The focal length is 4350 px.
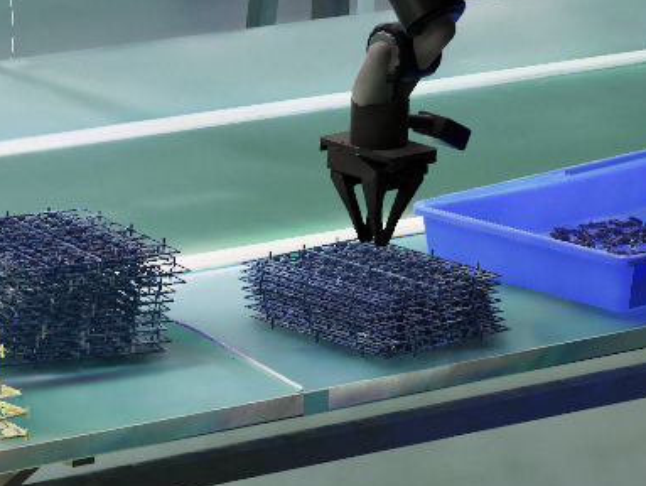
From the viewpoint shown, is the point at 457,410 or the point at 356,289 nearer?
the point at 356,289

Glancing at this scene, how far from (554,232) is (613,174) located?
0.124 meters

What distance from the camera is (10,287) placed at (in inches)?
164.41

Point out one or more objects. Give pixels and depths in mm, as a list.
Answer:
- dark plastic parts runner (44, 230): 4179 mm

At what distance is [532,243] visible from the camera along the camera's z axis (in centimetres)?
437.1

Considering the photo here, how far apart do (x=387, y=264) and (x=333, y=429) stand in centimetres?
41.6

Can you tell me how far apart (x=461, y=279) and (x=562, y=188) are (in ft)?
1.462

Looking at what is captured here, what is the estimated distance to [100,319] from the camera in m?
4.171

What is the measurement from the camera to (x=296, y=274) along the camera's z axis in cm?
419.3

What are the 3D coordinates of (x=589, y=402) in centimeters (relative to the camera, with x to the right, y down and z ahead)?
(29.5, 17.7, 482.9)

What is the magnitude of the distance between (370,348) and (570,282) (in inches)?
11.92

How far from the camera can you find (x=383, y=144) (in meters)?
4.165

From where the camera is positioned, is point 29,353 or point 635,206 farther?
point 635,206

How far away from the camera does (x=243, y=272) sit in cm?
423.0

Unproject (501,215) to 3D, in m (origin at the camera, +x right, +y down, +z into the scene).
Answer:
(0.188, -0.029, 4.579)

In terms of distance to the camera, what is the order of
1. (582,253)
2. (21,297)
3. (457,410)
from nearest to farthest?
(21,297) → (582,253) → (457,410)

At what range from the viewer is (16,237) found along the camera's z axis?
415.1 centimetres

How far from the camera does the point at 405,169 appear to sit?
418.7 centimetres
